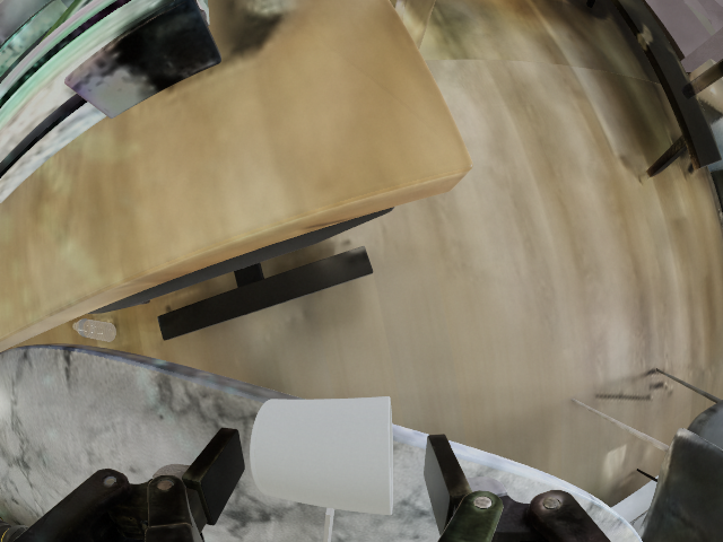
| farther one between the water bottle at (101,333) and the white cylinder at (353,442) | water bottle |
| depth of the spot at pixel (324,206) (cm) | 8.6 |
| the spot at pixel (42,183) depth (from camera) (cm) | 8.5 |
| the spot at pixel (679,103) depth value (cm) | 51.6 |
| closest between the spot at pixel (125,212) and the spot at pixel (505,429) | spot at pixel (125,212) |
| the spot at pixel (113,136) depth value (cm) | 8.6 |
| the spot at pixel (313,177) depth (from camera) (cm) | 8.6 |
